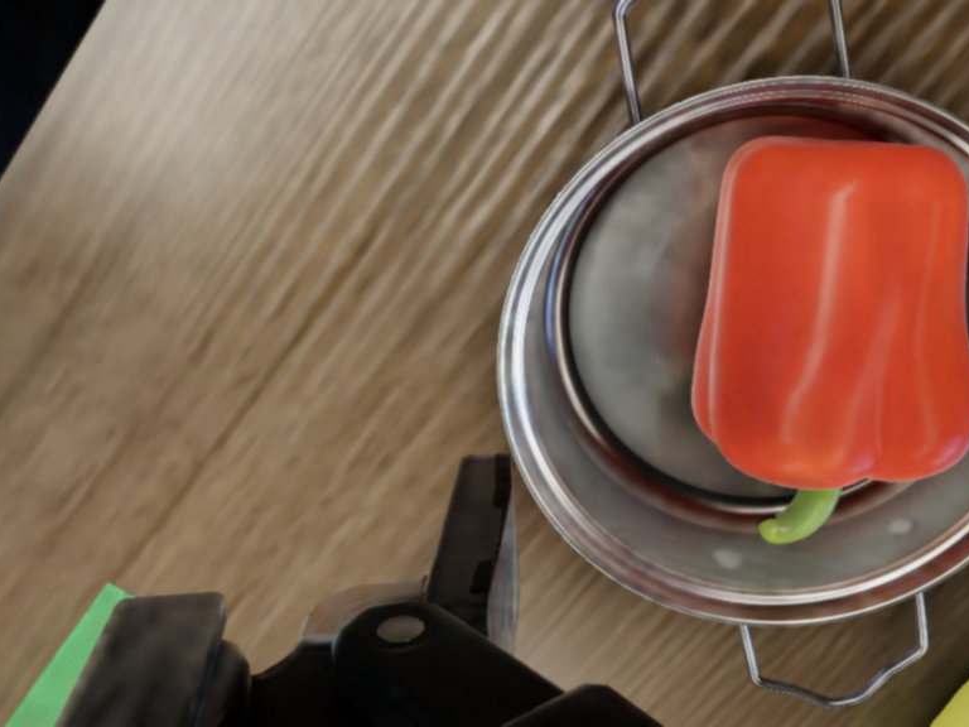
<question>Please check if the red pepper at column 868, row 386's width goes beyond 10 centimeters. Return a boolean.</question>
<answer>False</answer>
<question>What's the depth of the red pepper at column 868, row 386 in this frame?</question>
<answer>It's 19.3 centimeters away.</answer>
